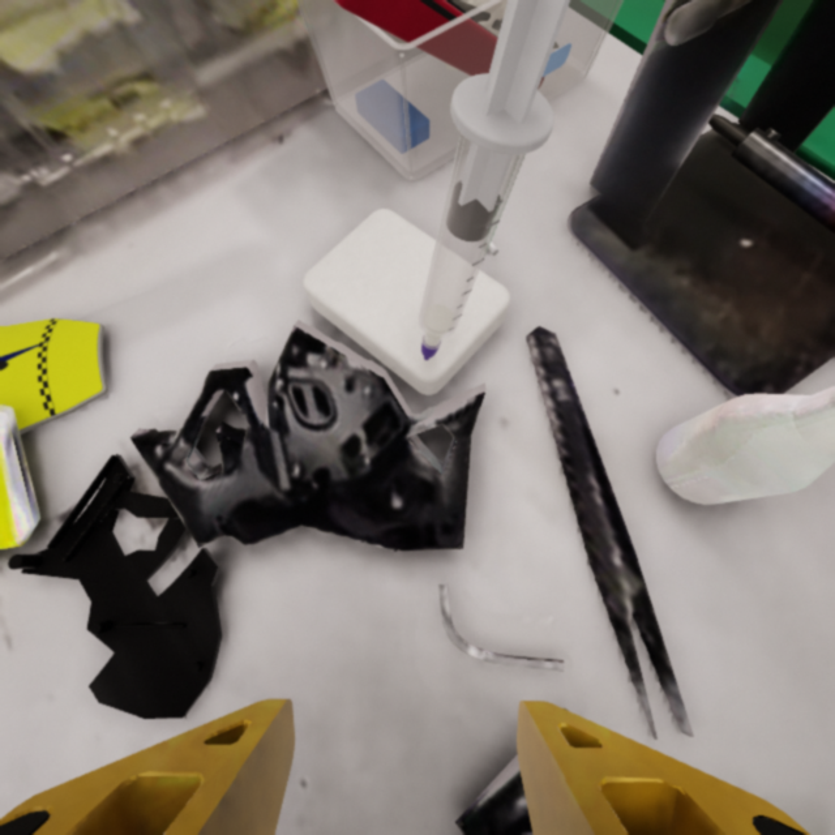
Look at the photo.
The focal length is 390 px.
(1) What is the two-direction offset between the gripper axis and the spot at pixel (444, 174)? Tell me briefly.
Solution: You'd move 1.5 cm to the right and 14.4 cm up.
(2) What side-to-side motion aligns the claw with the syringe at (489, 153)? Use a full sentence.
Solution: Measured left/right from the fingertips, the syringe at (489, 153) sits 1.4 cm to the right.
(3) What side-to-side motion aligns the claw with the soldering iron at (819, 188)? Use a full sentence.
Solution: Measured left/right from the fingertips, the soldering iron at (819, 188) sits 14.6 cm to the right.
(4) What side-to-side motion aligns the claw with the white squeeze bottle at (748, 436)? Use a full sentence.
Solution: Measured left/right from the fingertips, the white squeeze bottle at (748, 436) sits 8.7 cm to the right.
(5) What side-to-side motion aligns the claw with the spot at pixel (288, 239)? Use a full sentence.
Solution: Measured left/right from the fingertips, the spot at pixel (288, 239) sits 5.3 cm to the left.
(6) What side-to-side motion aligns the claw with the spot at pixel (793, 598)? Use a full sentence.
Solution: Measured left/right from the fingertips, the spot at pixel (793, 598) sits 12.0 cm to the right.
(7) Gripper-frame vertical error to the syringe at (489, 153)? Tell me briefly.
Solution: The gripper should go 10.1 cm up.
